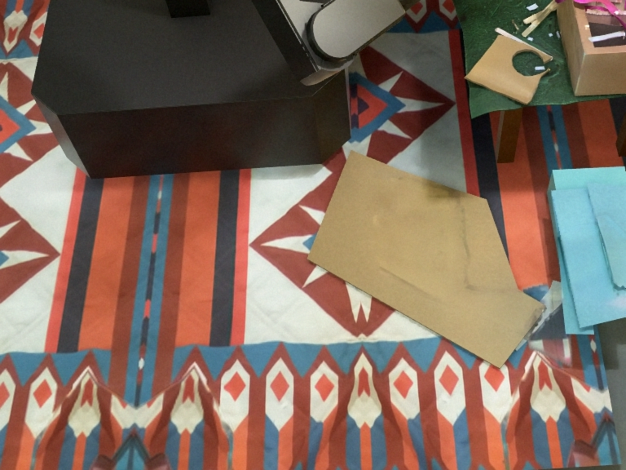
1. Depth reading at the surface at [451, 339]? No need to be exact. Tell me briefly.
The estimated depth of the surface at [451, 339] from the camera is 1.6 meters.
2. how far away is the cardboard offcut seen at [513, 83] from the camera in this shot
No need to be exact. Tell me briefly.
The range from the camera to the cardboard offcut seen at [513, 83] is 1.5 meters.
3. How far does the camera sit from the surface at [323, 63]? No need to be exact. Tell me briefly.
In this image, the depth of the surface at [323, 63] is roughly 1.3 meters.
